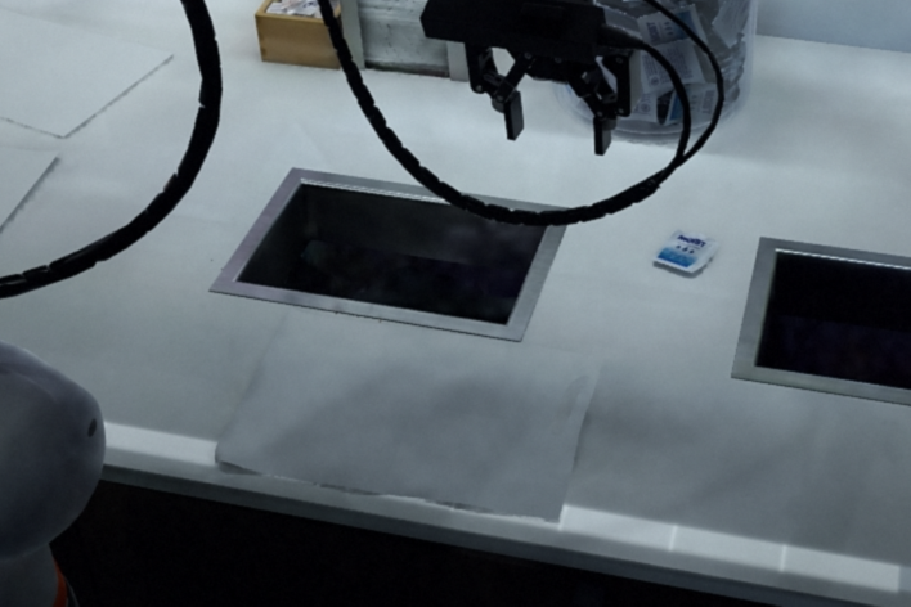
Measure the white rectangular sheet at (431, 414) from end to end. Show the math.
Actual span ≈ 27.7 cm
Edge pixels: (248, 387), (577, 437)
Span in the image = sqrt((577 - 248)^2 + (437 - 387)^2) = 333 px
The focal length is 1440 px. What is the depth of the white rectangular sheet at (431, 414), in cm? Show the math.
Depth = focal length * actual span / span in the image = 1440 * 27.7 / 333 = 119.8 cm
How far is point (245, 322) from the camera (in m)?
1.26
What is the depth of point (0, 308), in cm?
126.8
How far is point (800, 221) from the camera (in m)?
1.38
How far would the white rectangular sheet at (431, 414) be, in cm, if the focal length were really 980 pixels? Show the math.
Depth = focal length * actual span / span in the image = 980 * 27.7 / 333 = 81.5 cm
